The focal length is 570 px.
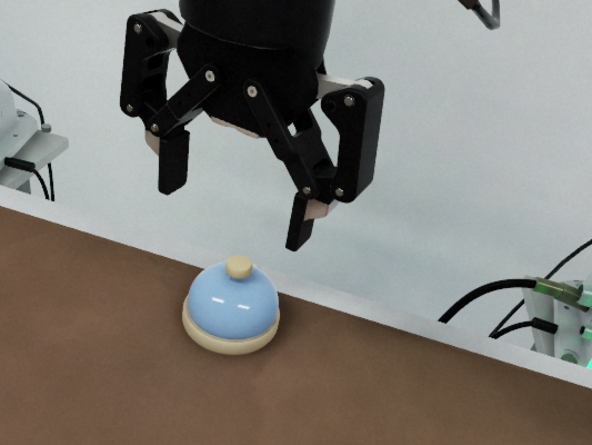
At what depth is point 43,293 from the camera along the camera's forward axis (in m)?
0.385

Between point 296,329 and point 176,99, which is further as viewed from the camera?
point 296,329

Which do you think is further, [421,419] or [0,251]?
[0,251]

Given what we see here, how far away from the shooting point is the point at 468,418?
359mm

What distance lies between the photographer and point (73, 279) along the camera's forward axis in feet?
1.311

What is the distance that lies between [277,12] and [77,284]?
0.244 m

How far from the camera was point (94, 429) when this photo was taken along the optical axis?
0.311 metres

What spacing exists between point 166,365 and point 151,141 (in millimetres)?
136

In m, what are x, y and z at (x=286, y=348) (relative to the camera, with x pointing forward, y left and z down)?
(0.381, 0.007, 0.084)

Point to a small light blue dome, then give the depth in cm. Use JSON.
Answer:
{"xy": [228, 304], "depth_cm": 35.7}

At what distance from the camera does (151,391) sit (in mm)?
337

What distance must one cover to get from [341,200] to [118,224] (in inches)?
9.94

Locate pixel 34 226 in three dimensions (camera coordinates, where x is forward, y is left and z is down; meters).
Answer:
(0.438, 0.198, 0.003)

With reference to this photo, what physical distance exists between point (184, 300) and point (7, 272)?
0.124m

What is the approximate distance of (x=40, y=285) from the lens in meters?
0.390

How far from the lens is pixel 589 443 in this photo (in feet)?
1.181

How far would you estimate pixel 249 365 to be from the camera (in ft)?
1.196

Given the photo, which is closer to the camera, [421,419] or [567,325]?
[421,419]
